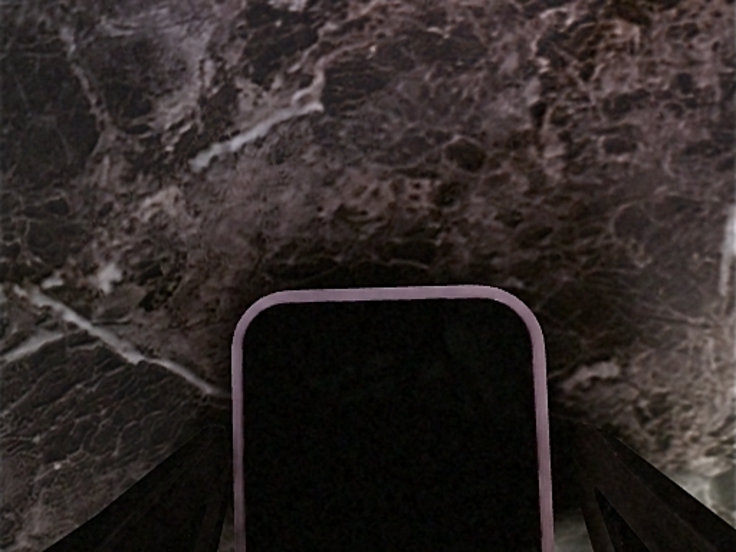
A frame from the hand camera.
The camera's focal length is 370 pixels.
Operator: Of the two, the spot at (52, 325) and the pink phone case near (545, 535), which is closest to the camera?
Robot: Going with the pink phone case near (545, 535).
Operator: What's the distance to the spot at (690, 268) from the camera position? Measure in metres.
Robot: Estimated at 0.096 meters.
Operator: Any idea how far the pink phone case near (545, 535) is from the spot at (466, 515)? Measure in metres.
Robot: approx 0.018 meters
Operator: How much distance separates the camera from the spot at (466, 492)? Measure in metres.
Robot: About 0.087 meters.
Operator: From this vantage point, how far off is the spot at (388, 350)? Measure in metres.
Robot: The camera is 0.090 meters from the spot at (388, 350).
